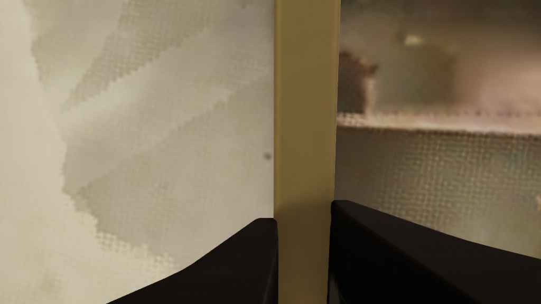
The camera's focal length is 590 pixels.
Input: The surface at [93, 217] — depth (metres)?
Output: 0.165
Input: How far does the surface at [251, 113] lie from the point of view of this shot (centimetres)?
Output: 16.6
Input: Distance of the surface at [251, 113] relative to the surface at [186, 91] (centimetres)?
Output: 1.9
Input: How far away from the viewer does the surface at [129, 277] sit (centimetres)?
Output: 16.4
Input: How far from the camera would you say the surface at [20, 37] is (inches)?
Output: 6.6
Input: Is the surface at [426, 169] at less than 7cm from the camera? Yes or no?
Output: No
